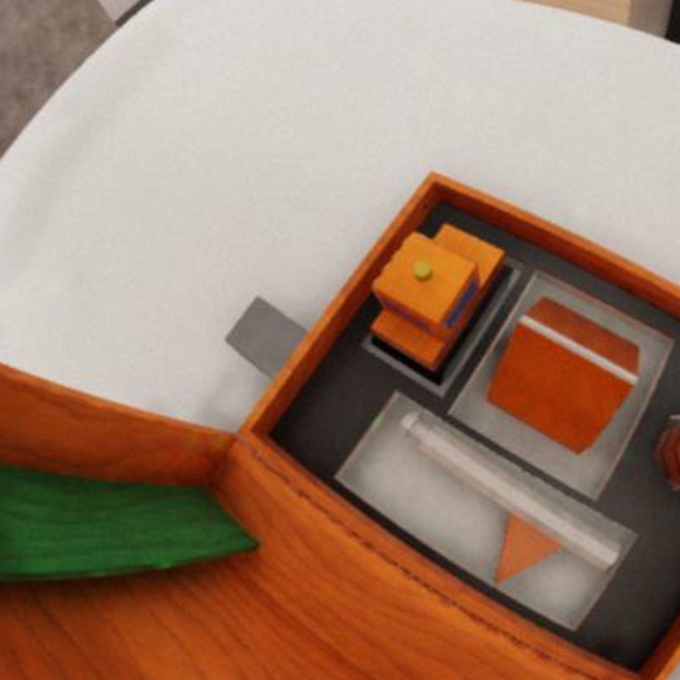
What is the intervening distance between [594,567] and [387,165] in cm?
14.0

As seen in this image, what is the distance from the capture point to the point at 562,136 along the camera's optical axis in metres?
0.128

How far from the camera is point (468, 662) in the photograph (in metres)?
0.072

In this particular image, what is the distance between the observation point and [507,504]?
9.1cm

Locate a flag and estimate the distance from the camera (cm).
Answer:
(536, 521), 8.7 cm

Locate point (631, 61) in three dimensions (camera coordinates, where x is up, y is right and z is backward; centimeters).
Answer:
(11.4, 12.0, -12.8)

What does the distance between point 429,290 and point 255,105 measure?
14.8cm

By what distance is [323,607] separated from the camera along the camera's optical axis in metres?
0.085

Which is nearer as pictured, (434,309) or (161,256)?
(434,309)

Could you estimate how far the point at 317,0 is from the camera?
20.9 cm

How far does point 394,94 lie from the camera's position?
0.159m

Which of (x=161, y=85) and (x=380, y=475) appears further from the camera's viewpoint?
(x=161, y=85)

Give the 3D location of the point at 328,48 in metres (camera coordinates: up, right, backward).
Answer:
(0.142, -0.009, -0.185)

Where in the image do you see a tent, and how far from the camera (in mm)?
(592,363), 78 mm

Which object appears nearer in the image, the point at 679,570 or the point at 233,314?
the point at 679,570

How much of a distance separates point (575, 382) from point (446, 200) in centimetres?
6.4

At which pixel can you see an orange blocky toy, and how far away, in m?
(446, 294), 0.089 m

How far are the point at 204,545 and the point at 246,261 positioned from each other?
0.100 metres

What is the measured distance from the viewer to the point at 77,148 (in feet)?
0.772

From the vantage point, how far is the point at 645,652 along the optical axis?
0.067 meters
